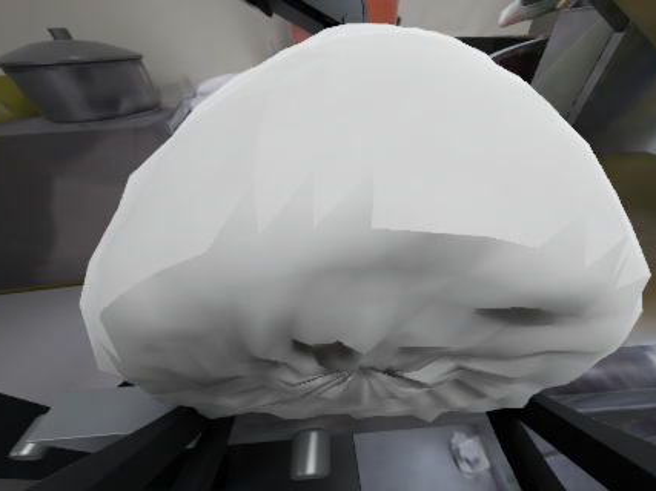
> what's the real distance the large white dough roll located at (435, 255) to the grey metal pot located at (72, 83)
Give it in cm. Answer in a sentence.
Measured in 3D, the distance from the large white dough roll located at (435, 255) to the grey metal pot located at (72, 83) is 125.6 centimetres.
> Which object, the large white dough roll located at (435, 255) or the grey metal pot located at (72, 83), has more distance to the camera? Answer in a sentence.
Of the large white dough roll located at (435, 255) and the grey metal pot located at (72, 83), the camera is farther from the grey metal pot.
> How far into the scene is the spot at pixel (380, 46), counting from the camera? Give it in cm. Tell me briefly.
The spot at pixel (380, 46) sits 5.3 centimetres from the camera.
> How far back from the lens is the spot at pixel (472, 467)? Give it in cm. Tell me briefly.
The spot at pixel (472, 467) sits 55.6 centimetres from the camera.
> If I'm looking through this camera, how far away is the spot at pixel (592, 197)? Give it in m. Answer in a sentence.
In camera coordinates, the spot at pixel (592, 197) has a depth of 0.033 metres.
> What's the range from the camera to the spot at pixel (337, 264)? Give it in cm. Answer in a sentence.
From the lens, the spot at pixel (337, 264) is about 3.2 centimetres away.
